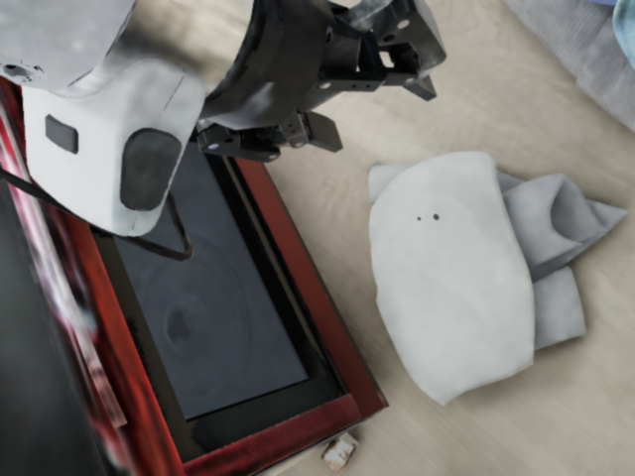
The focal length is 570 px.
- How far is the spot at pixel (507,416) from where the picture was taken?
- Roughly 0.478 meters.
- How far is the spot at pixel (199,25) from where the picture was taken?
- Roughly 0.187 meters.
- How far is the spot at pixel (436,306) from where the picture was taken?
- Roughly 0.449 meters.
- How far is the spot at pixel (289,415) from where the picture was taken?
- Roughly 0.414 meters.
- How far is the spot at pixel (611,12) from where the picture was taken?
- Roughly 0.411 meters.
- How far is the spot at pixel (115,207) from where the picture was taken?
- Roughly 0.204 meters.
- camera to the spot at pixel (260,59) distance pls
- The depth is 0.222 meters.
- Determine the distance from the spot at pixel (199,25) to the spot at pixel (611,12).
- Roughly 0.348 meters.
